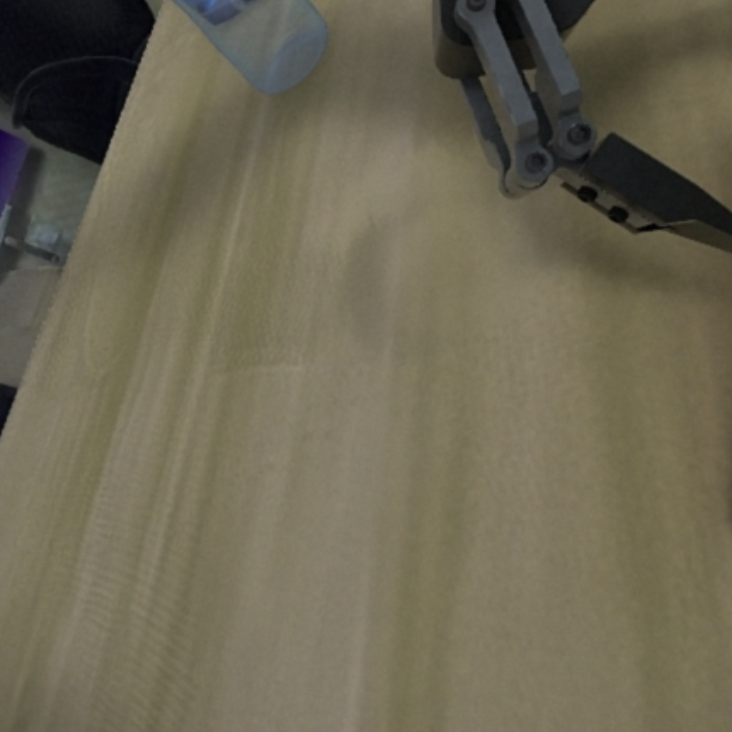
Say how far the black office chair located at (72, 55) is from the spot at (36, 615). Use m.

Roughly 1.433 meters.

From where this photo was taken, how far away is the black office chair located at (72, 55) in m?

Roughly 1.281 meters.

depth of the spot at (302, 392)
Use m.

Roughly 0.306 meters.

Which object has the greater depth, the spot at (434, 380) or the spot at (499, 719)?

The spot at (434, 380).

The spot at (310, 414) — depth in m?

Roughly 0.298 meters.

From where this photo was taken, how far away is the spot at (85, 101) in m?

Roughly 1.295 meters.

